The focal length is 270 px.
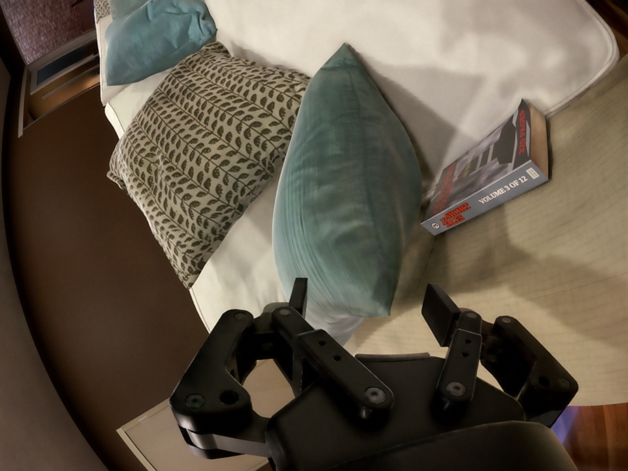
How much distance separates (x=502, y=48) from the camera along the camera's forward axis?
0.186 m

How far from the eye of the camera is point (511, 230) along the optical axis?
190mm

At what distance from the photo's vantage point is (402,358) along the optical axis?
89 mm

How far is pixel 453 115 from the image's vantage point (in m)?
0.290

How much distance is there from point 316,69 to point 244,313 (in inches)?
18.15

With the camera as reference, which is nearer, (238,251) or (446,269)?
(446,269)

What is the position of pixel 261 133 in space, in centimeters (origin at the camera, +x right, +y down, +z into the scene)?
(-8.8, -17.2, 43.6)

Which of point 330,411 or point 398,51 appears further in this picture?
point 398,51

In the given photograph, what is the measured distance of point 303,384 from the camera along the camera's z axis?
9.3cm

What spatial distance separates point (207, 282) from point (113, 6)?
4.194ft

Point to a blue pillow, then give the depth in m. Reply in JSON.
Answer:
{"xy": [369, 194], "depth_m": 0.206}

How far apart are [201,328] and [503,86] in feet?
6.514

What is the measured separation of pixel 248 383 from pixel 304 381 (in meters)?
1.917

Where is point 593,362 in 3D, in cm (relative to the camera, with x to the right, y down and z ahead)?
(18.7, 8.5, 10.0)

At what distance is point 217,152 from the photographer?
0.433 metres

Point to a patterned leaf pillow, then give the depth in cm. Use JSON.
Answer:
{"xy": [218, 98], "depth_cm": 45.0}

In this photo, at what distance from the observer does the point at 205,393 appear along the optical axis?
0.066 meters

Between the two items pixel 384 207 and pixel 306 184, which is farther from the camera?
pixel 306 184

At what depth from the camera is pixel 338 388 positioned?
0.071m
